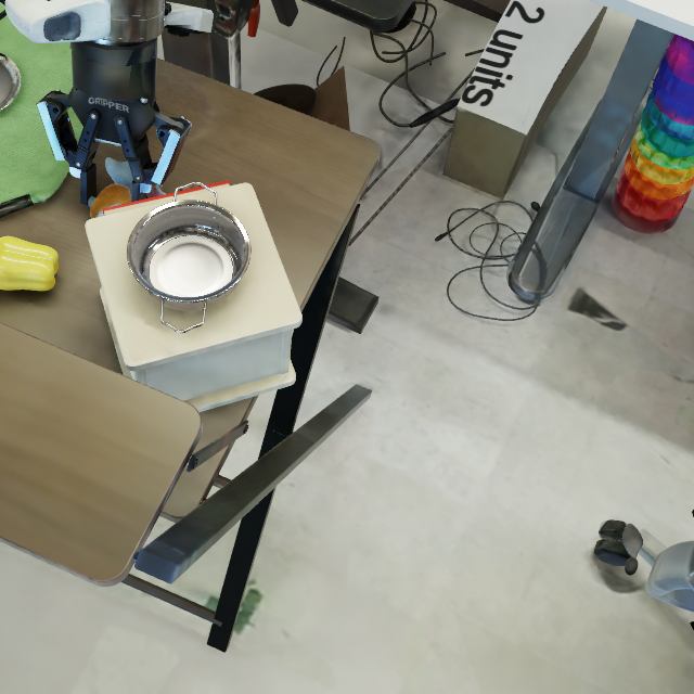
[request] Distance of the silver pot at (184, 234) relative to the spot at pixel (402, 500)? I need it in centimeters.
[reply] 85.8cm
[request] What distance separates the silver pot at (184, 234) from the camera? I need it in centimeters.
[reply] 88.5cm
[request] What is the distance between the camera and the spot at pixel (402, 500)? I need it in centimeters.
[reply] 164.1cm
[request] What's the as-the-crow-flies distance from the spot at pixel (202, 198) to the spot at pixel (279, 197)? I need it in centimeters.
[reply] 15.4cm
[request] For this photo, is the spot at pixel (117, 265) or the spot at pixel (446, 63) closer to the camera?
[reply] The spot at pixel (117, 265)
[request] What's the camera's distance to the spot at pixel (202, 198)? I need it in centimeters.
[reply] 90.6cm
